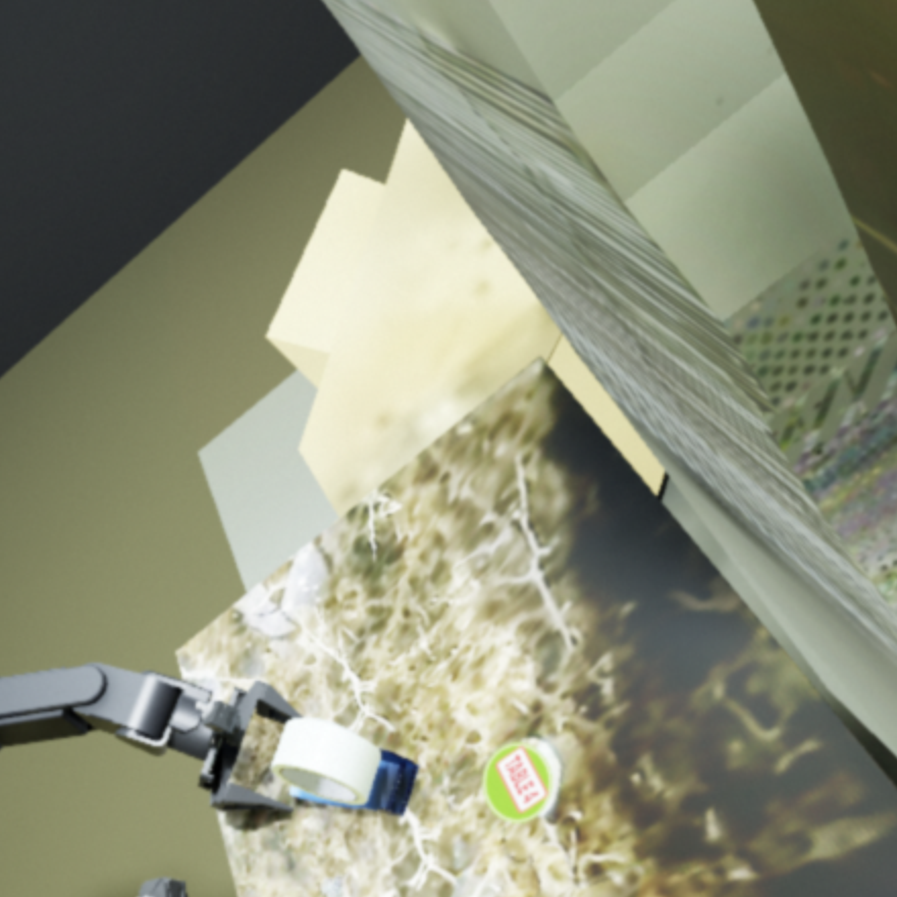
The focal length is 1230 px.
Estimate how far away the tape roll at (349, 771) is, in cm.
119.3
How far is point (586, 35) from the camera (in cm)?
59.4
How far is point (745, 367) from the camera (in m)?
0.695
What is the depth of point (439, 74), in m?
0.800
